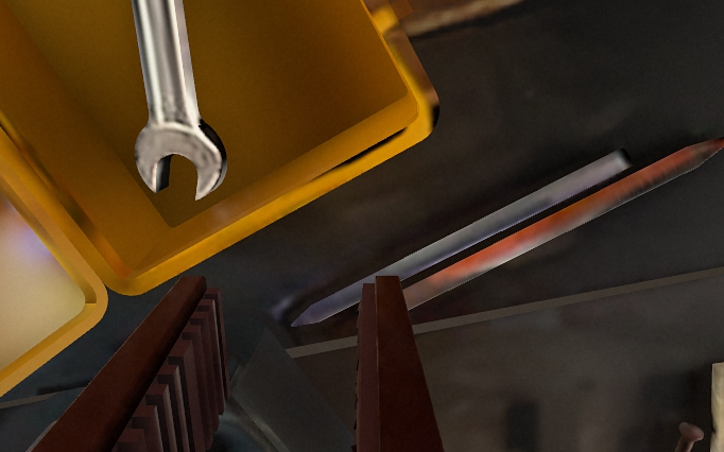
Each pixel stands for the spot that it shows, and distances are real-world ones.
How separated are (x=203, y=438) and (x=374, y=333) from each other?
30 millimetres

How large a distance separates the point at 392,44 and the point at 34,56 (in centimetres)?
11.2

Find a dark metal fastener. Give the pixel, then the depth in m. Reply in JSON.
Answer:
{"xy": [688, 441], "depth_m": 0.212}

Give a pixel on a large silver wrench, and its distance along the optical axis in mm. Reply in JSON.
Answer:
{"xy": [165, 47], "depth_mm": 174}

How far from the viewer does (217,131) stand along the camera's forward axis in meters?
0.19

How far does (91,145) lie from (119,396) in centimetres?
13.7

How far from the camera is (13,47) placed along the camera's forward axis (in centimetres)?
17.0

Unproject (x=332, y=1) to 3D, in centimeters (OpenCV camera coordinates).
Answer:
(-0.9, -6.6, 17.1)

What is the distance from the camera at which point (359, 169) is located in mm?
151

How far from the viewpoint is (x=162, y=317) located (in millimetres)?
82

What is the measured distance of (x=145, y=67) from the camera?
0.578ft

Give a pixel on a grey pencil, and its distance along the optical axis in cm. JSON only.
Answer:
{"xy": [344, 296], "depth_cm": 20.2}

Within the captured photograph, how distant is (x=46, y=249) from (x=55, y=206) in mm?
16

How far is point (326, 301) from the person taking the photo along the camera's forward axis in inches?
8.02

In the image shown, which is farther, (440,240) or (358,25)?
(440,240)

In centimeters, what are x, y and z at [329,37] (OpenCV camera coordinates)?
(-1.0, -5.6, 17.5)

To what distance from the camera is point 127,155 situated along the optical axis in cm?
19.1

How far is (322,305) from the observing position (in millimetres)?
204

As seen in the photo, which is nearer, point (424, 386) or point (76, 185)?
point (424, 386)

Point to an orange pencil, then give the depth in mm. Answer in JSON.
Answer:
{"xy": [442, 283], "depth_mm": 197}

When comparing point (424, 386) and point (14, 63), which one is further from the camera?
point (14, 63)
